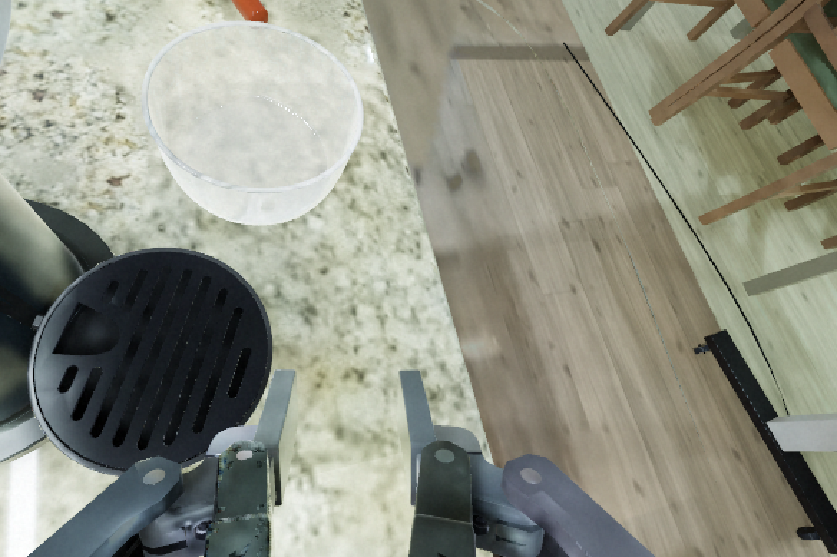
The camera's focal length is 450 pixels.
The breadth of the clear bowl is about twelve centimetres.
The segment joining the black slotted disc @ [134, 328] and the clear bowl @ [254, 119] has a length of eighteen centimetres.
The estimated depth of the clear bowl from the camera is thirty-one centimetres.
